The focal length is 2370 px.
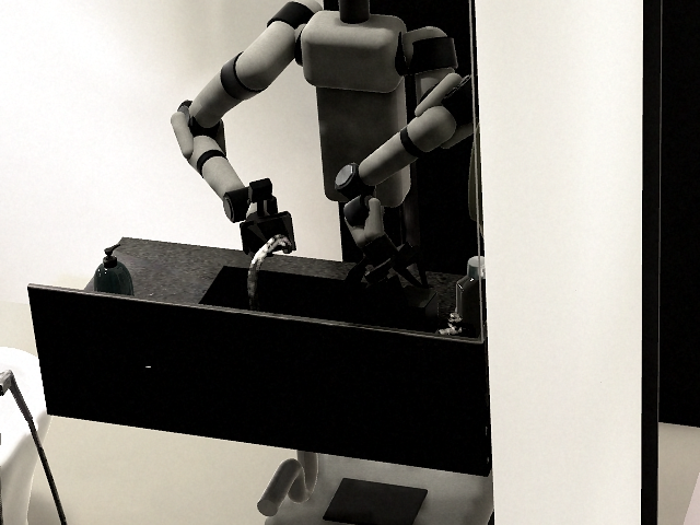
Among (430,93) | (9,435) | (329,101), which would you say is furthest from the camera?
(9,435)

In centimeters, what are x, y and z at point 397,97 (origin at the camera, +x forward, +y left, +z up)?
(474.5, -9.5, 33.0)

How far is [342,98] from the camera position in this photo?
4756 mm

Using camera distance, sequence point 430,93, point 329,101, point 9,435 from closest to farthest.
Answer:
point 430,93 < point 329,101 < point 9,435

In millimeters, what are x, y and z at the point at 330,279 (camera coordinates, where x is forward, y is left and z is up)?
(4764, 38, -34)

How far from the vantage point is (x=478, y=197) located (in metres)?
4.203

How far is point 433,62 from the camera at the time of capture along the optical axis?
4.643 meters

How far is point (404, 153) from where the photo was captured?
4.458 metres

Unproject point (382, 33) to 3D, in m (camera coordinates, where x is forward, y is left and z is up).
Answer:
(4.636, -0.063, 0.448)

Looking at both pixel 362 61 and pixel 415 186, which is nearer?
pixel 362 61

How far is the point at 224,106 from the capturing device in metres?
4.799

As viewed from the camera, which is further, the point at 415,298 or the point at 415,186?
the point at 415,186

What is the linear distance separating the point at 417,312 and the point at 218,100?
0.643 meters

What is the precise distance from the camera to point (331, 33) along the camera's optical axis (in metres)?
4.661

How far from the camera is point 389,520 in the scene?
5174mm

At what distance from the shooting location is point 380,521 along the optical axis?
5.173m

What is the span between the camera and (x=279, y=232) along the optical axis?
4.590 metres

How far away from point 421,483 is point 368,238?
96.6cm

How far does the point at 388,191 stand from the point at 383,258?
0.376 metres

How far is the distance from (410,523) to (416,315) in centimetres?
80.3

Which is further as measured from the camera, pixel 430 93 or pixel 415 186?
pixel 415 186

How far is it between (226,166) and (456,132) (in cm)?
57.0

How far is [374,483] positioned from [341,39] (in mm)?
1129
